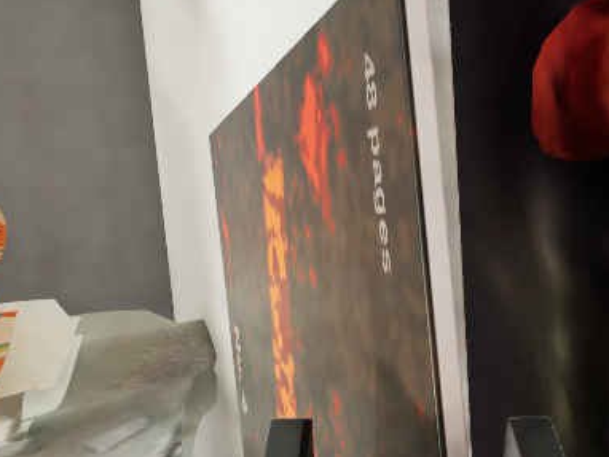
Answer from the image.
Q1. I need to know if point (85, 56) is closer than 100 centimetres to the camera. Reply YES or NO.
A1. YES

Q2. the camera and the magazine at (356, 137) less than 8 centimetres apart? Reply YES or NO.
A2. NO

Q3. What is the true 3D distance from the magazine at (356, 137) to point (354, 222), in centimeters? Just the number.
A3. 1.6

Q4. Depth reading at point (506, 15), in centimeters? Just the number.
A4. 28.6

